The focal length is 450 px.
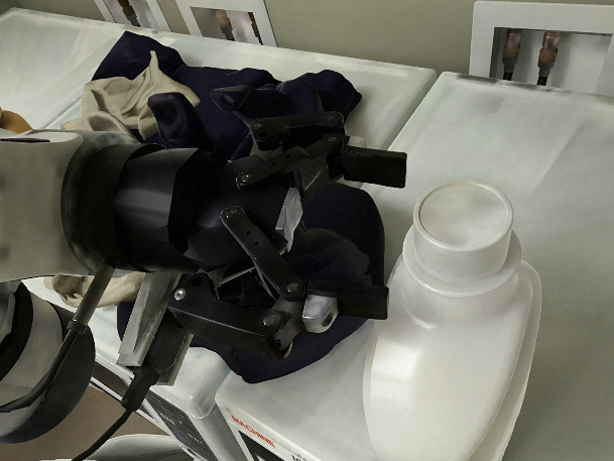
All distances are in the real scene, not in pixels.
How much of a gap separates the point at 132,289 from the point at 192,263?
0.262 meters

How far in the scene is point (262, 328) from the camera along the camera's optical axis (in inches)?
7.80

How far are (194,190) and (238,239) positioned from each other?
0.044 metres

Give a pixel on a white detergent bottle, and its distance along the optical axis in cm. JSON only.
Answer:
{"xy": [445, 371], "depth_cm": 22.6}

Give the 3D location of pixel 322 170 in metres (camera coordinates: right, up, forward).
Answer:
(0.010, 0.035, 0.275)

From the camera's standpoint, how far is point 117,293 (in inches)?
18.76

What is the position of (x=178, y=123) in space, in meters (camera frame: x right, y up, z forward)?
(-0.153, 0.127, 0.569)

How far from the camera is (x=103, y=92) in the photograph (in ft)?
2.699

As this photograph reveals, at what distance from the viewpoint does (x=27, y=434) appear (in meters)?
0.309

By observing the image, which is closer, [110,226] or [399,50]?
[110,226]

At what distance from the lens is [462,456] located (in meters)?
0.222

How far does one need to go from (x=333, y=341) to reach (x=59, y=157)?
1.099 ft

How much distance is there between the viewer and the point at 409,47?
958 mm

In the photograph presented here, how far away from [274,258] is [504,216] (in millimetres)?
109

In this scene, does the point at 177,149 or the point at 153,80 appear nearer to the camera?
the point at 177,149

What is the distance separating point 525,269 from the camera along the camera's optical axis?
25.9 centimetres

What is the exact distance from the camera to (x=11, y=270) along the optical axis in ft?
0.702
